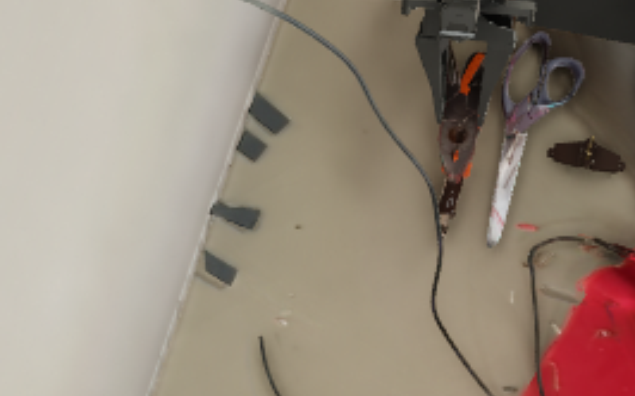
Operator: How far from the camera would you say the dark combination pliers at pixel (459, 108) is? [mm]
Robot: 793
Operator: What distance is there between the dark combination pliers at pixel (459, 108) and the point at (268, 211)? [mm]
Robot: 197
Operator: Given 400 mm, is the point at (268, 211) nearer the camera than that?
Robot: no
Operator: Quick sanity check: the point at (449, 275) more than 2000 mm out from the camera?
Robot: no
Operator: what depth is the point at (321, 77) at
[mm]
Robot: 909
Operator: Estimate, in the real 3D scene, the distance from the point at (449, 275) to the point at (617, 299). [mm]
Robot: 141
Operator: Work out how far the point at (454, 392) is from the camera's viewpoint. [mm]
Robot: 802
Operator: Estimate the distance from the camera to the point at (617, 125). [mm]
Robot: 857
